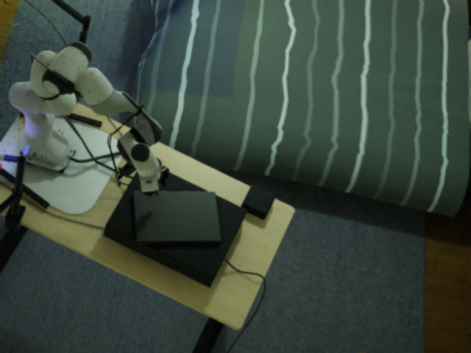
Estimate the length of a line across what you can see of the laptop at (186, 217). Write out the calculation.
True size ≈ 34.0 cm
Edge pixels: (134, 217), (218, 217)
Size in the image = 218 − 134 = 84 px
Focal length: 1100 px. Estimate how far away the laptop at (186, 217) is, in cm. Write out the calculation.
Depth = focal length × true size ÷ size in the image = 1100 × 34.0 ÷ 84 = 445.2 cm
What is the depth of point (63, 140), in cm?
445.2
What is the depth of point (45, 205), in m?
4.381
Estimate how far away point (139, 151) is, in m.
4.034
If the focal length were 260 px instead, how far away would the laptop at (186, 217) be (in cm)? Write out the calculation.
Depth = focal length × true size ÷ size in the image = 260 × 34.0 ÷ 84 = 105.2 cm
